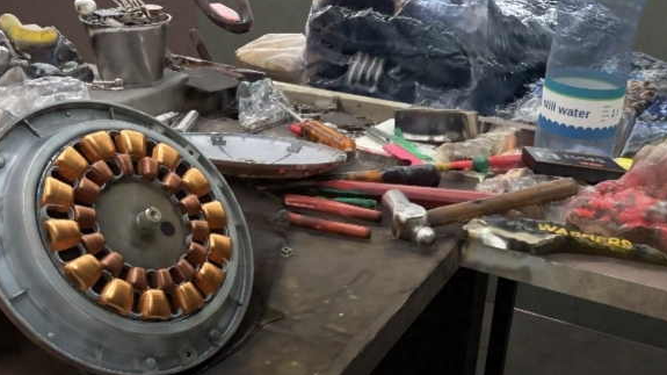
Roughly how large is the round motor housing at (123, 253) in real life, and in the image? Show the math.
Actual size ~ 20.7 cm
Edges: (1, 130), (219, 349)
Apparent size = sqrt((219 - 1)**2 + (349 - 130)**2) = 309 px
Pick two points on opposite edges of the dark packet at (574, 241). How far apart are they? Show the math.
Actual size ~ 18.3 cm
Edges: (461, 227), (664, 253)
Apparent size = sqrt((664 - 461)**2 + (253 - 227)**2) = 205 px
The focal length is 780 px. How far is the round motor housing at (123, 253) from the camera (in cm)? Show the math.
Depth = focal length * actual size / apparent size = 780 * 20.7 / 309 = 52.3 cm
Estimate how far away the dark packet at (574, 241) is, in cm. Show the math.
Depth = focal length * actual size / apparent size = 780 * 18.3 / 205 = 69.6 cm
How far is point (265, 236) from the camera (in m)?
0.703
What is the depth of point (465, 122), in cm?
90.1
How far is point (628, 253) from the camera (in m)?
0.702
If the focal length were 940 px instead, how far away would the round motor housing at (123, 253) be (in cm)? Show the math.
Depth = focal length * actual size / apparent size = 940 * 20.7 / 309 = 63.0 cm
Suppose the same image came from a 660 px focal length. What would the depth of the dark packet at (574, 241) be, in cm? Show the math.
Depth = focal length * actual size / apparent size = 660 * 18.3 / 205 = 58.9 cm
